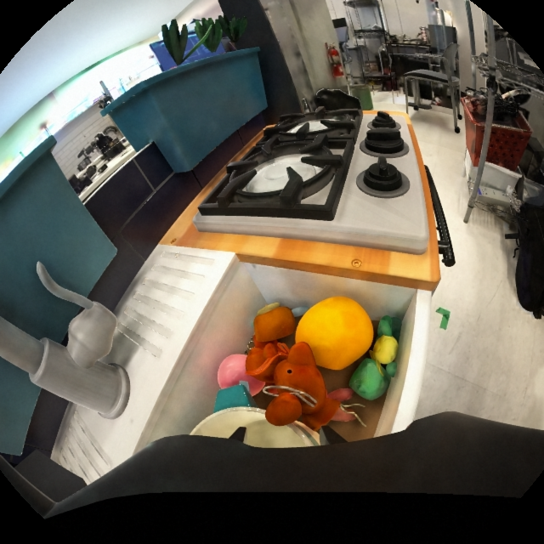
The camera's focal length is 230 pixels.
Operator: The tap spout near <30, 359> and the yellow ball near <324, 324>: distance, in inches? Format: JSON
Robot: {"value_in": 8.1}
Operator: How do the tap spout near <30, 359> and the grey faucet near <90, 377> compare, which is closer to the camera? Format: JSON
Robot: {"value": "tap spout"}
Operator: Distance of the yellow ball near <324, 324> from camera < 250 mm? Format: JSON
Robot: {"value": true}
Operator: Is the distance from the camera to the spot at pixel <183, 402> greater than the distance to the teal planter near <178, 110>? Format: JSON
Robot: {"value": false}
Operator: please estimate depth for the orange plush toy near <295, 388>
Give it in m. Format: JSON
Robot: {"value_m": 0.141}
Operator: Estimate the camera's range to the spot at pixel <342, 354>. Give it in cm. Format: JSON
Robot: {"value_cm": 15.8}
